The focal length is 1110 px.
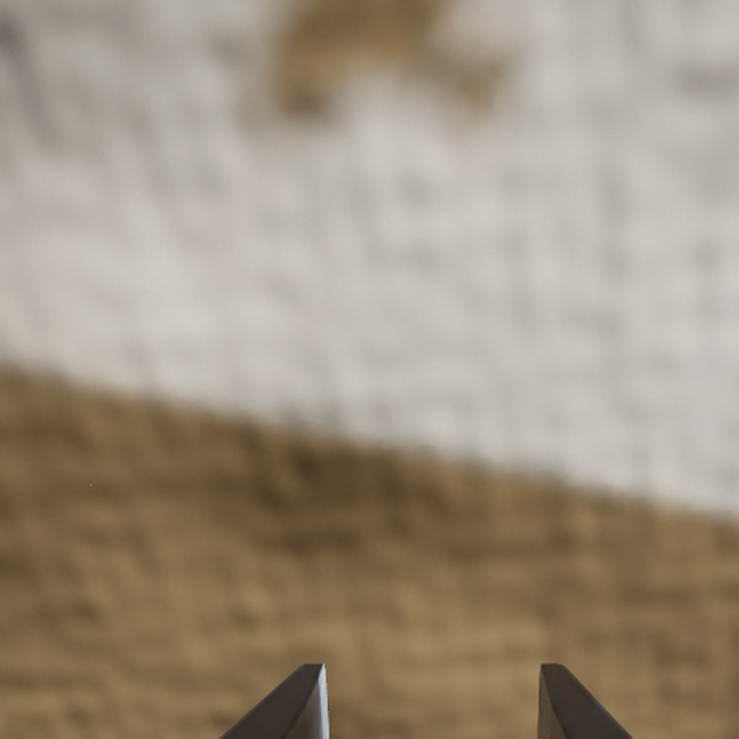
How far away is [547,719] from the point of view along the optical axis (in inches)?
5.02

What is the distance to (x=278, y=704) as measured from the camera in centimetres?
12.4

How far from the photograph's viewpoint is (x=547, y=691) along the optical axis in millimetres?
128

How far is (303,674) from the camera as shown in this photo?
0.14m

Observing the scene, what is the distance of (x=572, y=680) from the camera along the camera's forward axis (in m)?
0.13

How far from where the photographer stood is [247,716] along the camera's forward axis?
0.395ft

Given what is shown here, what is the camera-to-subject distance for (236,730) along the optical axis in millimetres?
116

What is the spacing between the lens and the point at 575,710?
0.12 m
